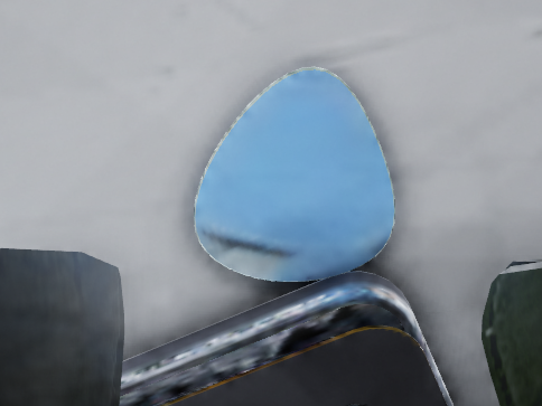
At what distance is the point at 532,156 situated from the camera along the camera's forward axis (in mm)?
128

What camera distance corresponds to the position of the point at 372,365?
129mm

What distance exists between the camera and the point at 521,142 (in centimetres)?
12.7

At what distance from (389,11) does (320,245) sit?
0.037 metres

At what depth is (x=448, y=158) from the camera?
0.417 ft

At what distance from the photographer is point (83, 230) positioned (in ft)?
0.419

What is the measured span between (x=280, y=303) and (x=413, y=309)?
2.3 centimetres

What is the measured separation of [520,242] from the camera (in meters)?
0.133

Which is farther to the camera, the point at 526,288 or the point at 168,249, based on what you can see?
the point at 168,249

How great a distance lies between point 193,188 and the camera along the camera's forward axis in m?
0.126

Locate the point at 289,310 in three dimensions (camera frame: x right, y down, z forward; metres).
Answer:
(0.003, 0.017, 0.128)

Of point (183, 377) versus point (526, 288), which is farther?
point (183, 377)

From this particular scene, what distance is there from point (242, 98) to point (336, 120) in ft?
0.047

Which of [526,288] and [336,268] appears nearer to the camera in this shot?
[526,288]

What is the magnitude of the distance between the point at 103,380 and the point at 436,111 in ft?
0.215

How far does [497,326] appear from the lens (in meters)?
0.100

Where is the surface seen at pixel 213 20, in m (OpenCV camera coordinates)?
(-0.008, -0.026, 0.116)
